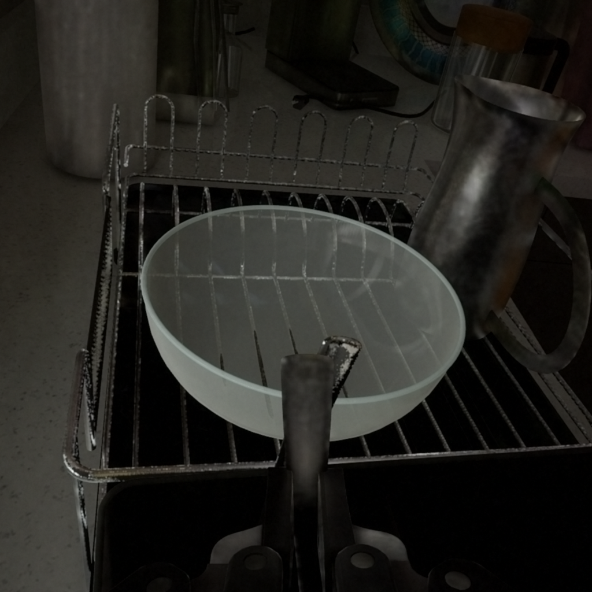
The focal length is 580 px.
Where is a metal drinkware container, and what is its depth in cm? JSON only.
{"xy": [514, 172], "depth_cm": 34.8}
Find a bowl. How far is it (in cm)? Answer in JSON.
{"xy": [230, 251], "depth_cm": 40.3}
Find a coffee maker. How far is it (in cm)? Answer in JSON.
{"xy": [295, 32], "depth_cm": 109.9}
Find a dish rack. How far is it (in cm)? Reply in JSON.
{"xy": [169, 441], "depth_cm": 35.1}
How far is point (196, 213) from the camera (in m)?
0.51
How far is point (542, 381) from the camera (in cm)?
54.8
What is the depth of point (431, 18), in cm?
127.1
